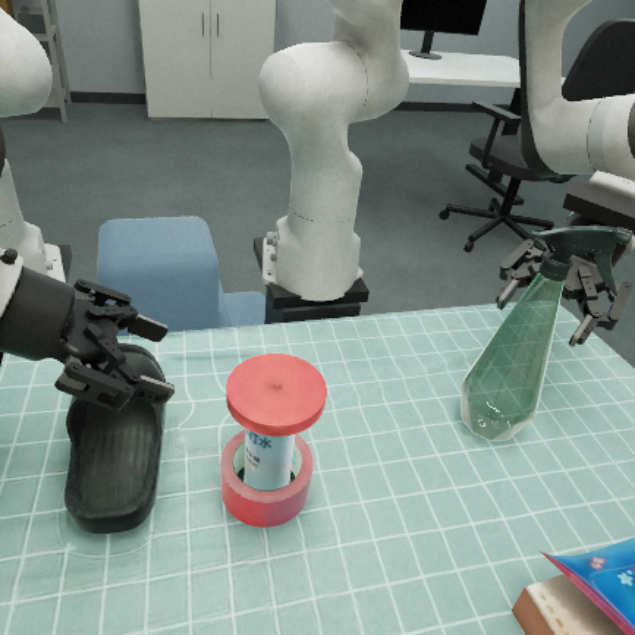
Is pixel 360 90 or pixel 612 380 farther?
pixel 612 380

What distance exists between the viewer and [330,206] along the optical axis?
2.557ft

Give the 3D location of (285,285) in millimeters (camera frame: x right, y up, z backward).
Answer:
(-55, 56, -876)

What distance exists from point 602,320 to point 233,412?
433 millimetres

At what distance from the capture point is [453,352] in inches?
32.40

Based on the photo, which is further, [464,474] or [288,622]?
[464,474]

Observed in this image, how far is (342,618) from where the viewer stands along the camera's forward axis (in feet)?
1.622

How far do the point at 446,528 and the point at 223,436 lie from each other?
283mm

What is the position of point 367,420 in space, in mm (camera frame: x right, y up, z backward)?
(67, -137, -692)

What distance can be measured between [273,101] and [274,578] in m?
0.549

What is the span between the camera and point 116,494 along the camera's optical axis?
0.544m

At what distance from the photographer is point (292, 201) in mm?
810

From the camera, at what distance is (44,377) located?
692 millimetres

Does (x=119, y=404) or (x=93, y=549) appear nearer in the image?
(x=119, y=404)

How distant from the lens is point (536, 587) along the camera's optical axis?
0.489 m

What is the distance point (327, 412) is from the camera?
69.5cm

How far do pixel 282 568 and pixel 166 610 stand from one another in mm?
113

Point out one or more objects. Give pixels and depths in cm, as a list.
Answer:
- red tape roll (233, 492): 53.6 cm
- red round lid (299, 396): 49.0 cm
- green spray bottle (530, 332): 58.3 cm
